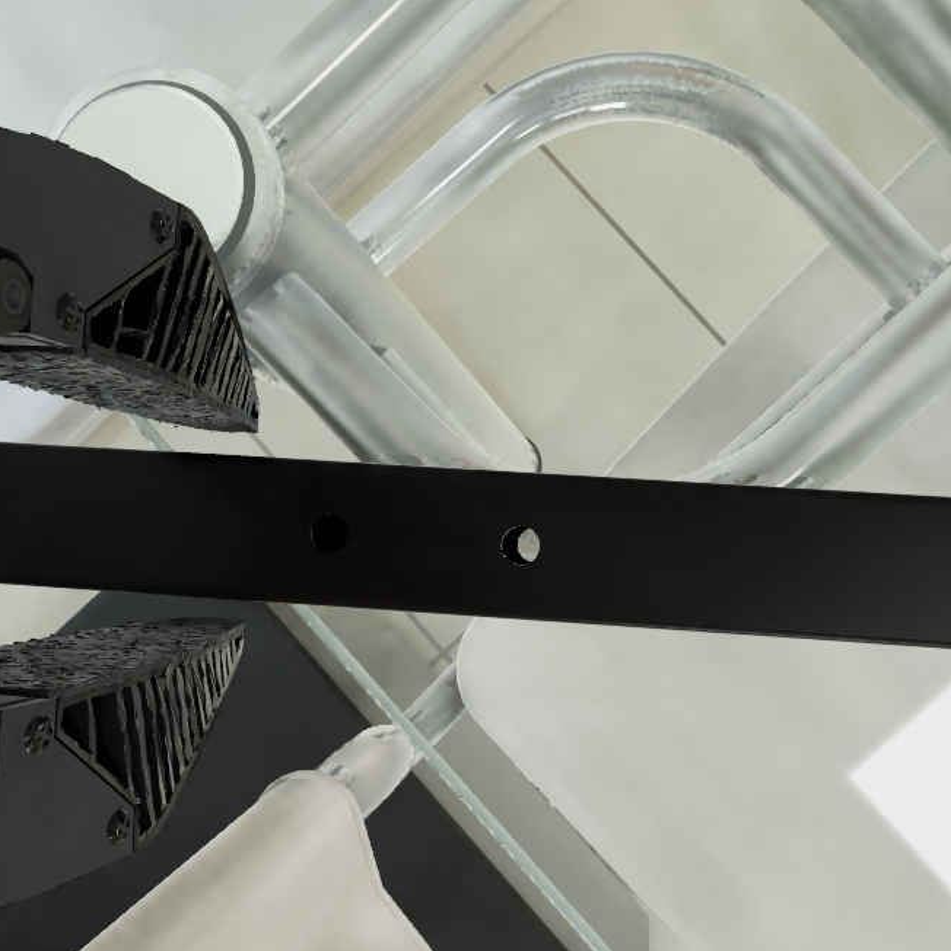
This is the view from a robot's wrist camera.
Q: Along the gripper's axis, how far is the surface at x=301, y=915 ahead of the jaws?
A: approx. 6.9 centimeters
Q: how much further forward from the gripper tips to the surface at x=301, y=932
A: approx. 6.7 centimeters
Q: Along the gripper's own up/down axis, how far is the surface at x=301, y=932 from the gripper's pointing line?
A: 10.1 centimeters down
Q: Is the arm lined up on the surface at x=301, y=915, give or take 4 centimeters? True or false?
A: false
